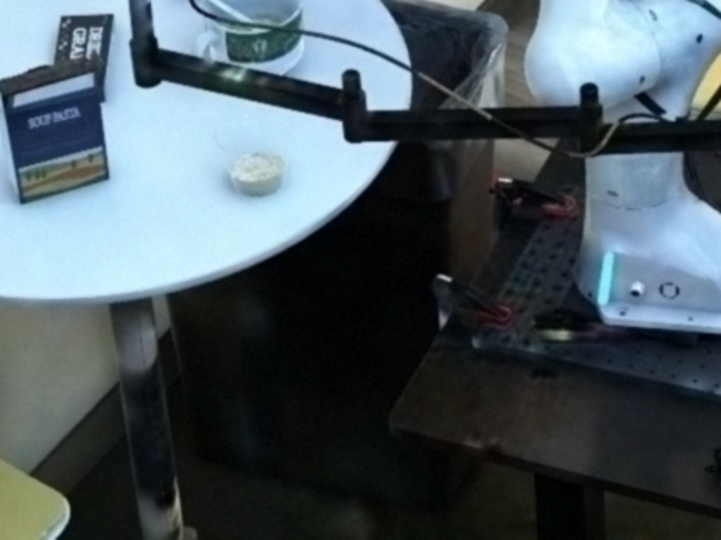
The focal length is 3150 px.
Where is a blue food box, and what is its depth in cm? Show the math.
Location: (63, 126)
Edges: (40, 65), (76, 189)
Size in the image = √((76 - 40)² + (189 - 65)²) = 129 px
Actual size ≈ 15.6 cm
Depth = focal length × actual size / size in the image = 3150 × 15.6 / 129 = 380.9 cm
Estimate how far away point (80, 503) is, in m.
4.72
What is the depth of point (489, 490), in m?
4.70
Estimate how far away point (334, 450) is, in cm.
465.7
